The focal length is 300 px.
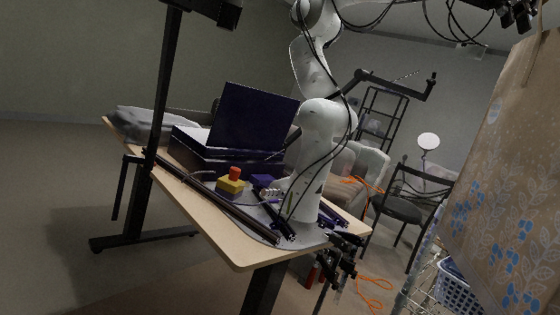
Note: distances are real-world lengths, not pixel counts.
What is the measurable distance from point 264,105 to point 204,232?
570 millimetres

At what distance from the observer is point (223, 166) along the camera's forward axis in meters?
1.141

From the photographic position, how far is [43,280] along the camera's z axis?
1393 mm

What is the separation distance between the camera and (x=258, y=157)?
1282 millimetres

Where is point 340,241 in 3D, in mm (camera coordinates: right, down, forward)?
(182, 256, 940)

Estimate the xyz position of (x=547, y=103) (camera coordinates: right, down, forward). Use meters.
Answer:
(0.328, -0.066, 0.380)

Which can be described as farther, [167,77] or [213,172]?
[213,172]

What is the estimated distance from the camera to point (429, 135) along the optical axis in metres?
2.219

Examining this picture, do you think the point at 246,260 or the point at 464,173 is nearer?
the point at 464,173

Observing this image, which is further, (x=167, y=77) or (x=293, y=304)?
(x=293, y=304)

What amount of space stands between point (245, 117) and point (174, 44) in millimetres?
509

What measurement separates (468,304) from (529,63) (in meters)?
0.777

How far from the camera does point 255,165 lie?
4.115 ft

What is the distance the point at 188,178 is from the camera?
1037 mm

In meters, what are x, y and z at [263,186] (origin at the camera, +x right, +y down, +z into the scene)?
(-0.067, 0.112, 1.189)

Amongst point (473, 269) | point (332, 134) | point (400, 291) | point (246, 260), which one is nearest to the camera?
point (473, 269)

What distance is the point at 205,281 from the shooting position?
1.718 m

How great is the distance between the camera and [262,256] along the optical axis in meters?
0.797

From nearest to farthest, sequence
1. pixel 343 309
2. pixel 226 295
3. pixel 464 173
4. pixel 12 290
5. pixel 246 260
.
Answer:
pixel 464 173 < pixel 246 260 < pixel 12 290 < pixel 226 295 < pixel 343 309

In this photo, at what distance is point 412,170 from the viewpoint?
7.467 feet

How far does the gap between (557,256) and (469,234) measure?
0.177 m

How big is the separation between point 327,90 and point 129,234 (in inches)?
55.45

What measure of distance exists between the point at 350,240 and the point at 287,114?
0.578m
